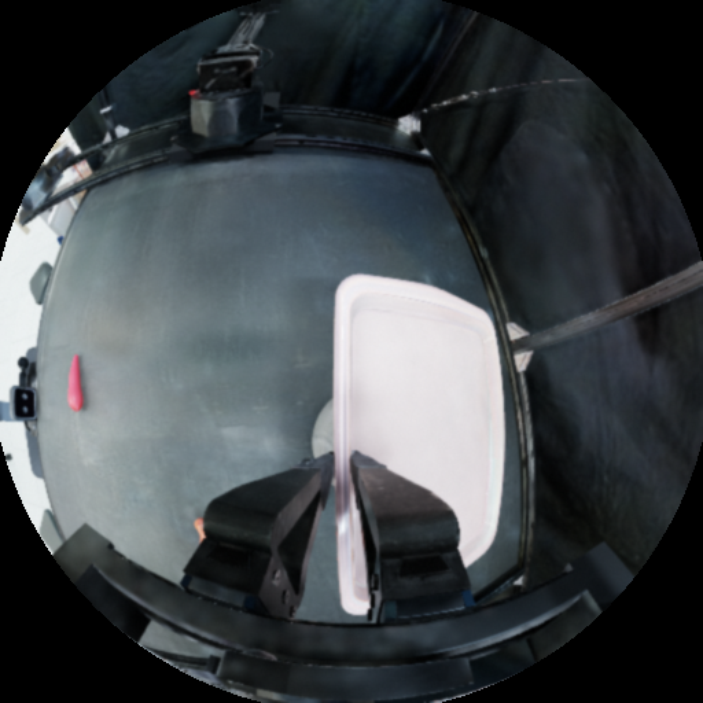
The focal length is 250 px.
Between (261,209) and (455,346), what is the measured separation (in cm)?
30.3

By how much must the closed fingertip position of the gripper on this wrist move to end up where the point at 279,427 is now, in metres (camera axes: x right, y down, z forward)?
(-0.070, 0.024, 0.118)

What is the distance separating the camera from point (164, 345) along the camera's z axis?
22.5 centimetres

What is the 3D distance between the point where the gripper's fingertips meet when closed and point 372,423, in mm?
25

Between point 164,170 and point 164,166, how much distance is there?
1.7cm

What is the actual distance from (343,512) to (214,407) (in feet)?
0.60

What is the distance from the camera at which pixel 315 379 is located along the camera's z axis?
0.26 metres

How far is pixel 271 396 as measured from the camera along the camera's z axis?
0.25m

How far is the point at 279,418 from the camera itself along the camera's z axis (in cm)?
24.4

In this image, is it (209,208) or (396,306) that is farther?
(209,208)

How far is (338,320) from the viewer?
0.425ft

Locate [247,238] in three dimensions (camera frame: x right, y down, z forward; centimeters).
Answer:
(-13.3, -14.5, 27.8)

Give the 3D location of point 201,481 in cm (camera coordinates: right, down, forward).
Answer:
(-15.8, 13.6, 20.5)

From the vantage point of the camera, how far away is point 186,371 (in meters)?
0.23

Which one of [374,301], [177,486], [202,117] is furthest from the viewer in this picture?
[202,117]

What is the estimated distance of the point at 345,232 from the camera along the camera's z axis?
0.32 m

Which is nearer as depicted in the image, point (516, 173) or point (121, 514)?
point (121, 514)

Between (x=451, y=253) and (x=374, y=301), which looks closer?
(x=374, y=301)

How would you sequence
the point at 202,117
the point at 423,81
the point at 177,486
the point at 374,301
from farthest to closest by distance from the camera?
the point at 423,81, the point at 202,117, the point at 177,486, the point at 374,301

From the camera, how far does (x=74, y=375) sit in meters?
0.17

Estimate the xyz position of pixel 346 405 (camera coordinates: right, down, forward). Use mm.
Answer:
(-2, 27, 121)

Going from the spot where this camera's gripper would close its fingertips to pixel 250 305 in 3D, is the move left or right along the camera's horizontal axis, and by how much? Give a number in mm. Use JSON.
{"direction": "left", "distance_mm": 109}

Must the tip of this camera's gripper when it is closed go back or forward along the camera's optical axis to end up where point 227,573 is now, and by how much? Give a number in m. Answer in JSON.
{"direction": "back", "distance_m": 0.089}

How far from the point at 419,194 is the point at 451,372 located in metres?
0.37

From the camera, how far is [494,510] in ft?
0.53

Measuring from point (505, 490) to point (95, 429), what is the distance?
0.57 meters

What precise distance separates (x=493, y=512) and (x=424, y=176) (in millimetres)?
550
